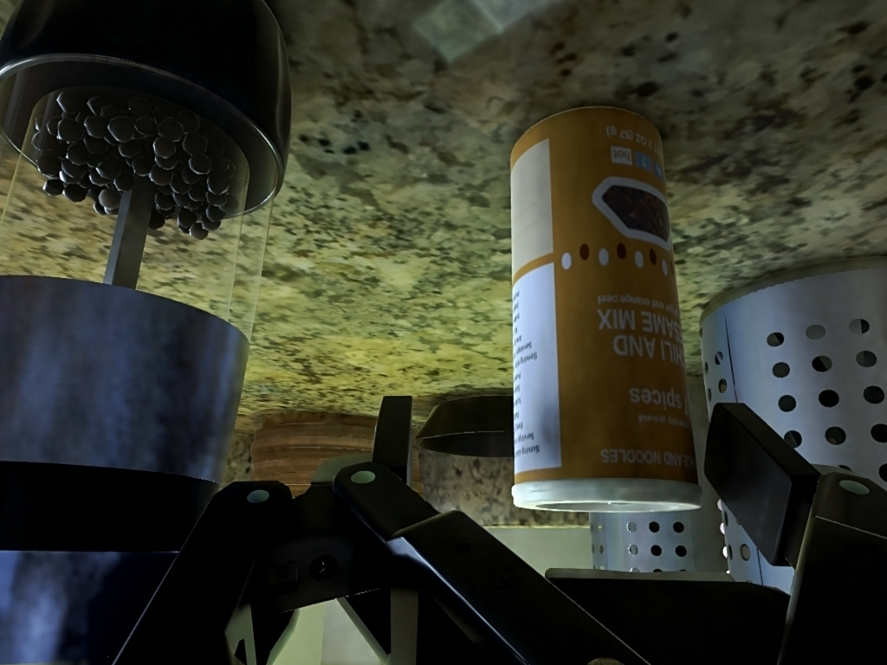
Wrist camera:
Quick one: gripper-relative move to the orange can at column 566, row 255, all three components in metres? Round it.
Estimate: 0.00 m right, 0.04 m up and 0.01 m forward.
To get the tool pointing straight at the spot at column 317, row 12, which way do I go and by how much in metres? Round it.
Slide 0.06 m left and 0.10 m up.
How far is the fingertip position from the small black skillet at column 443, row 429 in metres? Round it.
About 0.35 m from the small black skillet at column 443, row 429.
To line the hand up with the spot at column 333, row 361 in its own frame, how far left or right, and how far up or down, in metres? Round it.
To center the spot at column 333, row 361 on the tool axis, the gripper moves 0.11 m left and 0.08 m down.
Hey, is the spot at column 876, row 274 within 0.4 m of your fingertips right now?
yep
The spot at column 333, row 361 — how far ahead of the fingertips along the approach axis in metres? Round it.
Close to 0.25 m.
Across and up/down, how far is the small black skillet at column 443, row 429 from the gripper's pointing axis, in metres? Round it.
In the end effector's frame, pointing the fingers straight at the small black skillet at column 443, row 429 calls for a shift of 0.03 m left and 0.16 m down.
